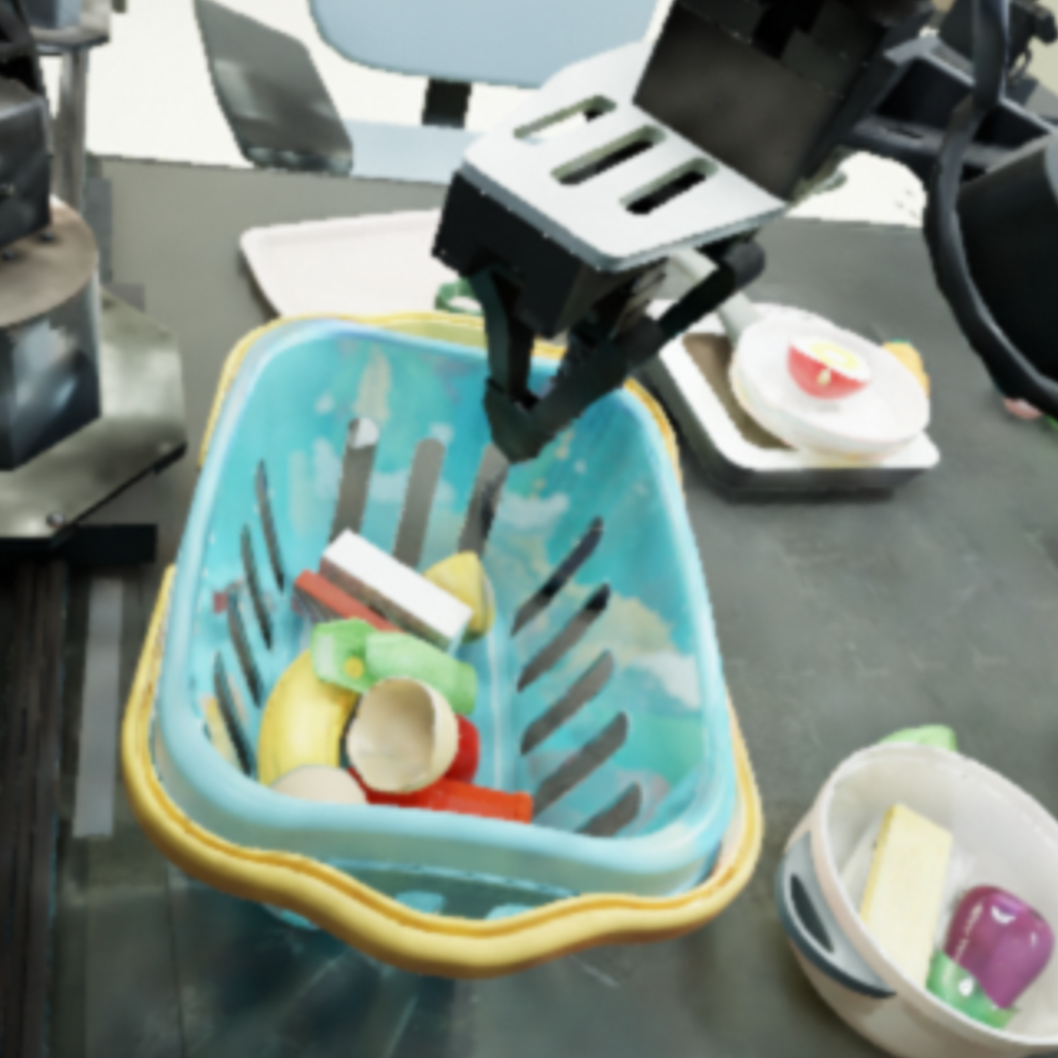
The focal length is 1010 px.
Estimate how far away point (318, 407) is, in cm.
44.4
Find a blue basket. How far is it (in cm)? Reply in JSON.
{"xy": [196, 819], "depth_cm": 27.3}
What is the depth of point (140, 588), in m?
0.470
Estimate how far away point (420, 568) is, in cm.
49.5
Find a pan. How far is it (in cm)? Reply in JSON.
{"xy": [871, 423], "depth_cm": 61.7}
